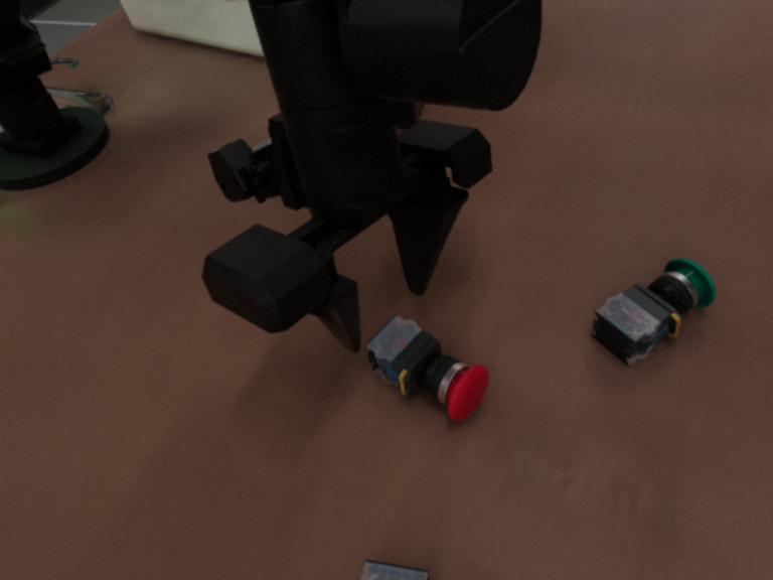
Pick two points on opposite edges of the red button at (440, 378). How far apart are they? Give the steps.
Real size ≈ 8.3 cm
Opposite edges: (373, 336), (478, 403)
Size in pixels = √((478 − 373)² + (403 − 336)²) = 125 px
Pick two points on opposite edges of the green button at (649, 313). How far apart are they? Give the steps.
Real size ≈ 8.3 cm
Opposite edges: (601, 344), (709, 275)
Size in pixels = √((709 − 601)² + (344 − 275)²) = 128 px
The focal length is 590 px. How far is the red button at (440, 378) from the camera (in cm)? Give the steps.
Distance from the camera = focal length × real size ÷ size in pixels = 590 × 8.3 ÷ 125 = 39.2 cm
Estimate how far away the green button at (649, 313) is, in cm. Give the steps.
Distance from the camera = focal length × real size ÷ size in pixels = 590 × 8.3 ÷ 128 = 38.3 cm
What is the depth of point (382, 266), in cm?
48.5
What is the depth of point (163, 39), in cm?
85.0
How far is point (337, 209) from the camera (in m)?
0.309
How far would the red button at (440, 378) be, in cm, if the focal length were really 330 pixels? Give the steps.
Distance from the camera = focal length × real size ÷ size in pixels = 330 × 8.3 ÷ 125 = 21.9 cm
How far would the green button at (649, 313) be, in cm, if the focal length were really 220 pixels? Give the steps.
Distance from the camera = focal length × real size ÷ size in pixels = 220 × 8.3 ÷ 128 = 14.3 cm
